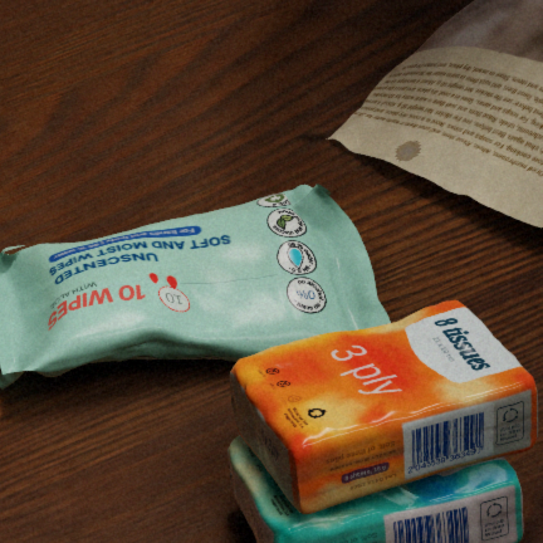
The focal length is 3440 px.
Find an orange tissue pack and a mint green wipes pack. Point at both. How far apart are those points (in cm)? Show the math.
Orange tissue pack: at (312, 420), depth ≈ 93.0 cm
Mint green wipes pack: at (101, 289), depth ≈ 104.0 cm
Offset in the image plane ≈ 6.6 cm
Depth offset = 104.0 − 93.0 = 11.0 cm
Distance = √(offset in the image plane² + depth offset²) = √(6.6² + 11.0²) = 12.8 cm
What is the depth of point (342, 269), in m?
1.06
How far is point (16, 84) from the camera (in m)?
1.20
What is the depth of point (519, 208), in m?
1.08
